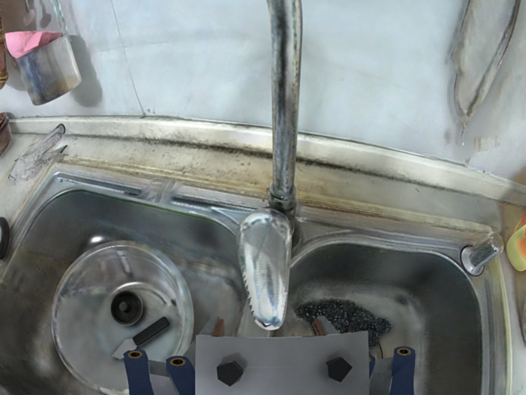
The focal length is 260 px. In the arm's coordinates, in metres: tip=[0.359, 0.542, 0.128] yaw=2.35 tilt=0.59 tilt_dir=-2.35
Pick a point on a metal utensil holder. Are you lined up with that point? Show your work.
Metal utensil holder: pixel (50, 66)
Going straight down, the gripper lands at: (266, 345)
Offset right in the picture ≈ -0.301 m
Offset up in the picture ≈ 0.268 m
Picture right, in the arm's axes = (cos(yaw), sin(yaw)) = (cos(2.35), sin(2.35)) = (-0.703, 0.711)
Picture up, in the arm's axes = (-sin(yaw), cos(yaw)) = (-0.711, -0.703)
Move = offset right × picture right + offset up × picture up = -0.301 × (-0.703, 0.711) + 0.268 × (-0.711, -0.703) = (0.021, -0.402) m
New position = tip + move = (0.359, 0.542) + (0.021, -0.402) = (0.380, 0.140) m
Length of the move = √(0.021² + (-0.402)²) = 0.403 m
Lined up (within 0.02 m)? 0.403 ≥ 0.02, so no
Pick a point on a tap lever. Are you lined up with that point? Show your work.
Tap lever: pixel (261, 236)
Going straight down, the gripper lands at: (266, 345)
Offset right in the picture ≈ -0.005 m
Offset up in the picture ≈ 0.085 m
Picture right, in the arm's axes = (cos(yaw), sin(yaw)) = (cos(2.35), sin(2.35)) = (-0.703, 0.711)
Picture up, in the arm's axes = (-sin(yaw), cos(yaw)) = (-0.711, -0.703)
Move = offset right × picture right + offset up × picture up = -0.005 × (-0.703, 0.711) + 0.085 × (-0.711, -0.703) = (-0.057, -0.063) m
New position = tip + move = (0.359, 0.542) + (-0.057, -0.063) = (0.302, 0.479) m
Length of the move = √((-0.057)² + (-0.063)²) = 0.085 m
Lined up (within 0.02 m)? 0.085 ≥ 0.02, so no
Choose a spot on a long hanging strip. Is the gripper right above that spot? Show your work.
Long hanging strip: pixel (474, 79)
Going straight down, the gripper lands at: (266, 345)
Offset right in the picture ≈ 0.243 m
Offset up in the picture ≈ 0.215 m
Picture right, in the arm's axes = (cos(yaw), sin(yaw)) = (cos(2.35), sin(2.35)) = (-0.703, 0.711)
Picture up, in the arm's axes = (-sin(yaw), cos(yaw)) = (-0.711, -0.703)
Move = offset right × picture right + offset up × picture up = 0.243 × (-0.703, 0.711) + 0.215 × (-0.711, -0.703) = (-0.324, 0.022) m
New position = tip + move = (0.359, 0.542) + (-0.324, 0.022) = (0.035, 0.564) m
Length of the move = √((-0.324)² + 0.022²) = 0.325 m
Lined up (within 0.02 m)? 0.325 ≥ 0.02, so no
